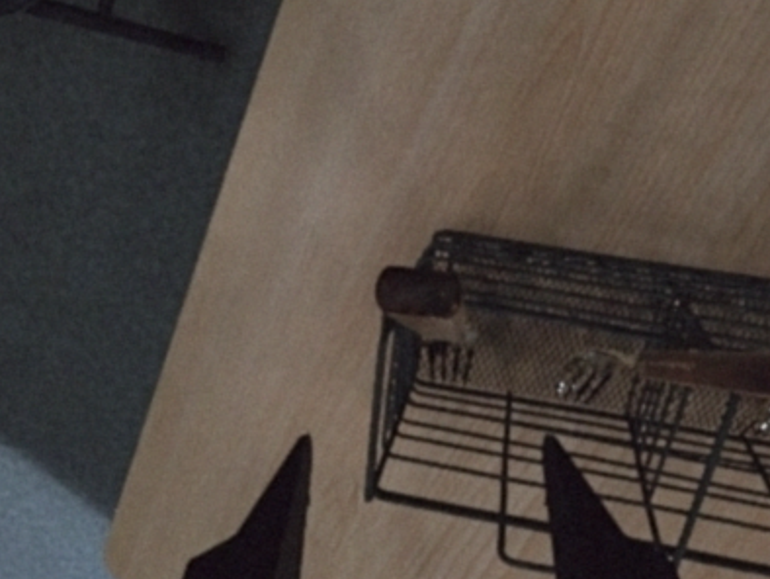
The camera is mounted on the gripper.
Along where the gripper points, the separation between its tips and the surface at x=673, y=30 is 0.22m.
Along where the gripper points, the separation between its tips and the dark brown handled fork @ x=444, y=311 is 0.02m.
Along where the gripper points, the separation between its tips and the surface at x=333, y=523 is 0.19m.
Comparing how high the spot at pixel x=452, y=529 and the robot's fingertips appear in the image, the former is lower.
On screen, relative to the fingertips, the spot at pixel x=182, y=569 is lower.
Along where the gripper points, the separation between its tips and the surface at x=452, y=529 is 0.18m.
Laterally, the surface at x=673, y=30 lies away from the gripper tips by 0.11m to the right.
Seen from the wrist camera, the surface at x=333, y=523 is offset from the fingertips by 0.05m to the left.
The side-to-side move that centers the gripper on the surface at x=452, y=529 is 0.02m to the right.
